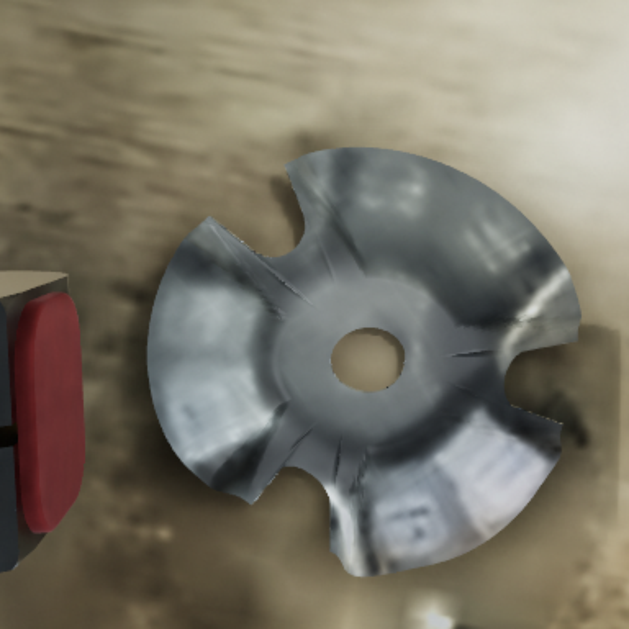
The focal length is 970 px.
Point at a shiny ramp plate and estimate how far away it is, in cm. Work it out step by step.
Position in the image: (457, 438)
Opposite edges: (186, 235), (554, 464)
Apparent size = √((554 − 186)² + (464 − 235)²) = 433 px
True size ≈ 8.5 cm
Distance from the camera = focal length × true size / apparent size = 970 × 8.5 / 433 = 19.0 cm
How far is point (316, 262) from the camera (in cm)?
19.4
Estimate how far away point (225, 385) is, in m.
0.193
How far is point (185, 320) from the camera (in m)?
0.188
